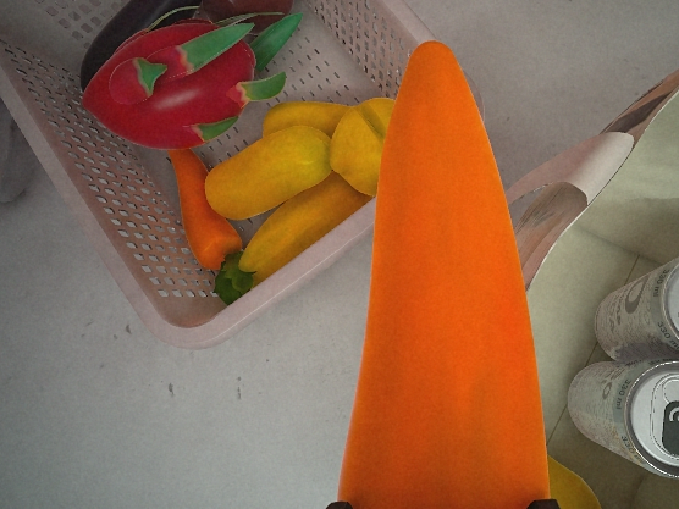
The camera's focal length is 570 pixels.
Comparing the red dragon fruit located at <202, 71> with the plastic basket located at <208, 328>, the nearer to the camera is the plastic basket.
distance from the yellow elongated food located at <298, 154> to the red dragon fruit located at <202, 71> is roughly 0.099 m
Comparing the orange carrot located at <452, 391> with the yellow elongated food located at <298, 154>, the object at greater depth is the yellow elongated food.
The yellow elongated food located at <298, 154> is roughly 0.048 m across.
